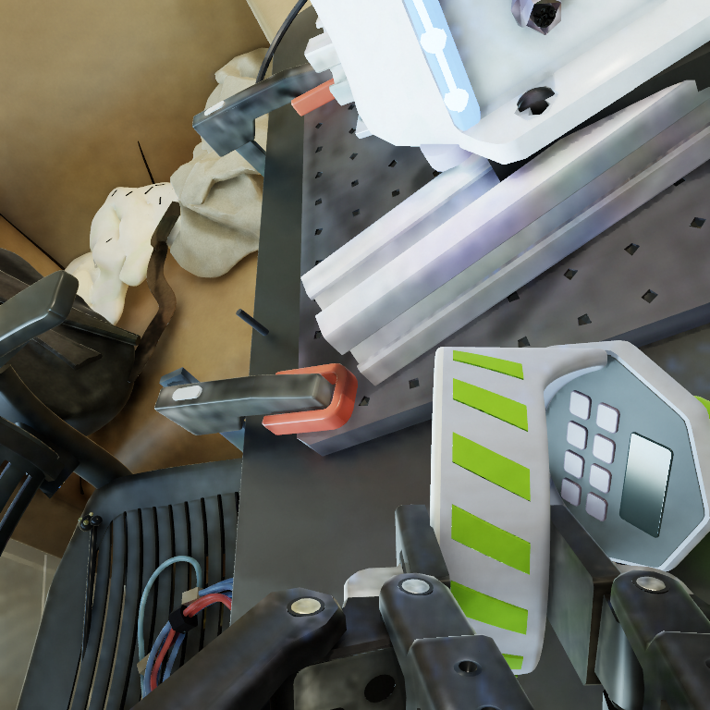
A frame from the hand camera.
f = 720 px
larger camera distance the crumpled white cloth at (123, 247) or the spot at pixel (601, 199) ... The crumpled white cloth at (123, 247).
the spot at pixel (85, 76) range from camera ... 110.5 cm.
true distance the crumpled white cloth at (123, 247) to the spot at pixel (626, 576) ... 106.3 cm.
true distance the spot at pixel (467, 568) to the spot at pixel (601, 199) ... 19.0 cm.
